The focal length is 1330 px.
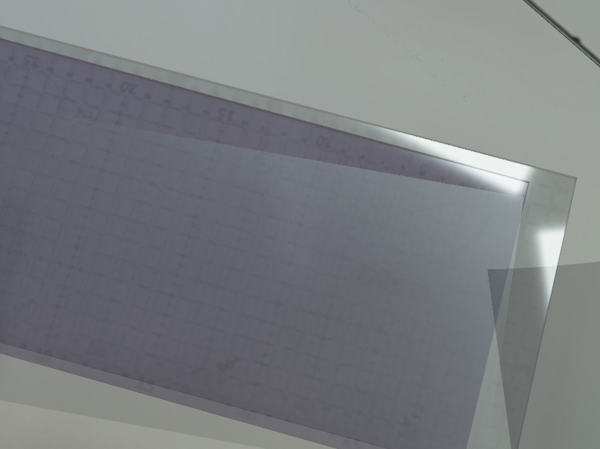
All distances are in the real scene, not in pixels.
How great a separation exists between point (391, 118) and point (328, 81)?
3.6 centimetres

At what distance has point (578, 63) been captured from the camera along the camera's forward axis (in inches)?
26.39

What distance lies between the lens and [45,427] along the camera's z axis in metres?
0.607

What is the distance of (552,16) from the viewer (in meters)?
0.676

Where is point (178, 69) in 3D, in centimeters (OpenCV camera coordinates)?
(-6.0, -7.6, 65.5)

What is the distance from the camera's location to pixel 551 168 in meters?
0.655

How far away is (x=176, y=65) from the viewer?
656 millimetres

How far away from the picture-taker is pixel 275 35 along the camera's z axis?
663mm

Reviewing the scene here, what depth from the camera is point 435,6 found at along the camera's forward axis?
2.208ft

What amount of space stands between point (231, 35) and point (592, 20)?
0.596 ft

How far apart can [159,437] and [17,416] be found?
0.066m

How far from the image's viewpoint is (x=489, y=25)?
2.206 ft

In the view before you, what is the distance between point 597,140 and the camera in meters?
0.661

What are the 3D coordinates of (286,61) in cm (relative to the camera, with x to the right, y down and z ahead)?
(-0.7, -8.1, 66.0)

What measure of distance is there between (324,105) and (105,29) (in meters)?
0.115

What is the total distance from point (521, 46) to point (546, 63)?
0.015 m

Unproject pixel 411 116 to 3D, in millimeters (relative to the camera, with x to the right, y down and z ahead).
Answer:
(55, -53, 657)
